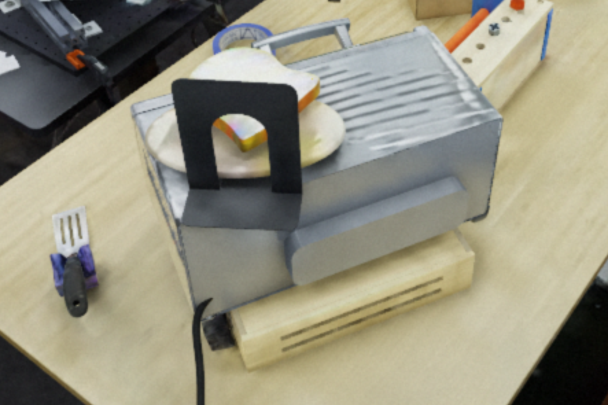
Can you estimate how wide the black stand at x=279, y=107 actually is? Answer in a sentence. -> That'd be about 11.9 cm.
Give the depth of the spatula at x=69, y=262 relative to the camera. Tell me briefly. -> Close to 108.8 cm.
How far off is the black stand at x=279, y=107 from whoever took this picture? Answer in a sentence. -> The camera is 83.6 cm from the black stand at x=279, y=107.
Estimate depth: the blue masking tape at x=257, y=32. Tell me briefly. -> 147.9 cm or so.
